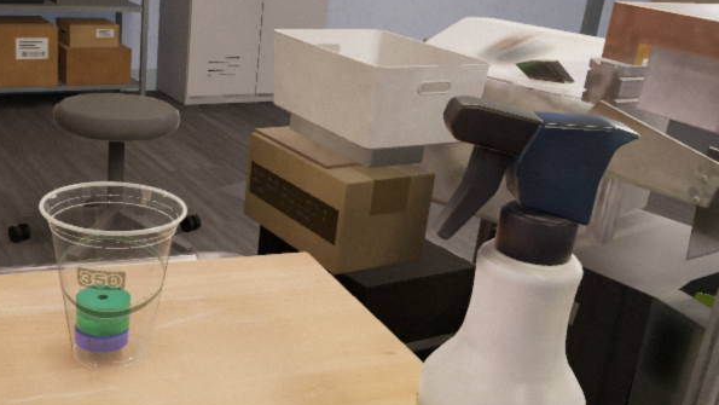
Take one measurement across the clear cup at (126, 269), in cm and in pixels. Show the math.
Physical span ≈ 12.3 cm
Edges: (106, 181), (146, 355)
Span in pixels = √((146 − 106)² + (355 − 181)²) = 179 px
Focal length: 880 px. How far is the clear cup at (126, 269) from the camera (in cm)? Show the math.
Depth = focal length × physical span ÷ span in pixels = 880 × 12.3 ÷ 179 = 60.5 cm
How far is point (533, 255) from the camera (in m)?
0.33
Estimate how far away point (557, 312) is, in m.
0.34
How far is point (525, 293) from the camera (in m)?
0.33
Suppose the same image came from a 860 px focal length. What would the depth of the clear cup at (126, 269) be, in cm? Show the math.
Depth = focal length × physical span ÷ span in pixels = 860 × 12.3 ÷ 179 = 59.1 cm
